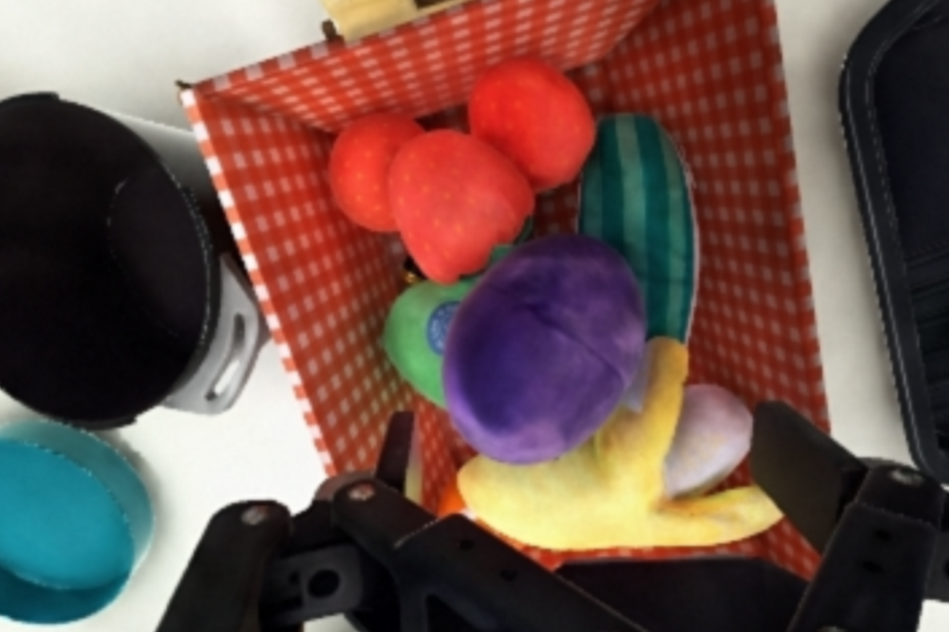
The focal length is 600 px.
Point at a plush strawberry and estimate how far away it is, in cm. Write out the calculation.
Position in the image: (482, 211)
Edge pixels: (407, 142), (500, 257)
Apparent size = √((500 - 407)² + (257 - 142)²) = 148 px
True size ≈ 5.3 cm
Depth = focal length · true size / apparent size = 600 · 5.3 / 148 = 21.5 cm
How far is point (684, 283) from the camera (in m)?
0.234
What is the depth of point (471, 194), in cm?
20.5
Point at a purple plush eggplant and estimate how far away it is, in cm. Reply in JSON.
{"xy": [501, 356], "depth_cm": 18.6}
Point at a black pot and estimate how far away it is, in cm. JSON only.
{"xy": [116, 238], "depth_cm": 29.5}
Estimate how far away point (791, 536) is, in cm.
25.3
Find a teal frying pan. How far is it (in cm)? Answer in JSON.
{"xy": [17, 504], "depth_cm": 33.9}
